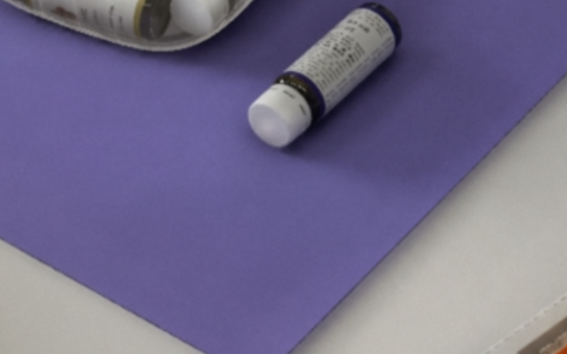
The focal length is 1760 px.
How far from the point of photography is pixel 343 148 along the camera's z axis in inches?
27.49

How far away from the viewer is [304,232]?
0.664m

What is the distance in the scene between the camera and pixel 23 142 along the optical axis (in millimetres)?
705

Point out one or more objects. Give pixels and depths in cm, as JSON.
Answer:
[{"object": "white bottle", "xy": [364, 49], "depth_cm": 71.1}]

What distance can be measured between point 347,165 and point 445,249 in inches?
2.28

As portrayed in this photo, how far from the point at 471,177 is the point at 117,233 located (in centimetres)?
13.9

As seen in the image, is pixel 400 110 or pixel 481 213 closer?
pixel 481 213

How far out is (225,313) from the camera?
63.4cm

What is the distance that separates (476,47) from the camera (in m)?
0.743

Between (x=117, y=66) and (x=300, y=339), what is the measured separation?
6.87 inches

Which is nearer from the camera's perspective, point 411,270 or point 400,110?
point 411,270

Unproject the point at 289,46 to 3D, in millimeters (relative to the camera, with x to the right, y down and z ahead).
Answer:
(2, -56, 747)

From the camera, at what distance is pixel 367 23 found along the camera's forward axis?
0.718 metres

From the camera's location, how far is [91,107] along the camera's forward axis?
721 mm

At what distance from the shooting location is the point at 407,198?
676 mm

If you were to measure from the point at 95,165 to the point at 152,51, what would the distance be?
73 mm

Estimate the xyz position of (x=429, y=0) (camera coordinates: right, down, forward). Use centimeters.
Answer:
(6.4, -7.7, 76.8)
